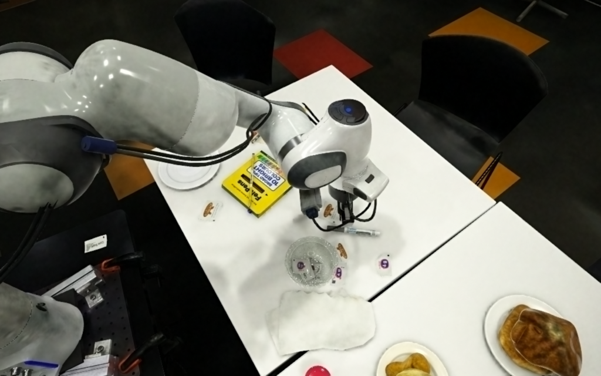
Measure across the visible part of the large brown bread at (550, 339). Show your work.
True size ≈ 10.8 cm
Opposite edges: (539, 366), (560, 317)
Size in pixels = sqrt((560 - 539)^2 + (366 - 317)^2) = 53 px
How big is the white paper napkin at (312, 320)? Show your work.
True size ≈ 24.4 cm
Opposite edges: (267, 324), (373, 315)
Size in pixels = sqrt((373 - 267)^2 + (324 - 315)^2) = 106 px
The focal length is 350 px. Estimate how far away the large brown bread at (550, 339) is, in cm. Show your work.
Distance from the camera = focal length * true size / size in pixels = 350 * 10.8 / 53 = 71.3 cm
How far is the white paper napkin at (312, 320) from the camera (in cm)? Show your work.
Distance from the camera = focal length * true size / size in pixels = 350 * 24.4 / 106 = 80.6 cm
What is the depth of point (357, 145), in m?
0.597
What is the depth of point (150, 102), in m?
0.370
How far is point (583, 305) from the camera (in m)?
0.790
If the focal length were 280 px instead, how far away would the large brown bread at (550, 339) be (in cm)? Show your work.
Distance from the camera = focal length * true size / size in pixels = 280 * 10.8 / 53 = 57.1 cm
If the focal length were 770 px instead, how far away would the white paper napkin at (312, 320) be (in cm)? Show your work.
Distance from the camera = focal length * true size / size in pixels = 770 * 24.4 / 106 = 177.2 cm
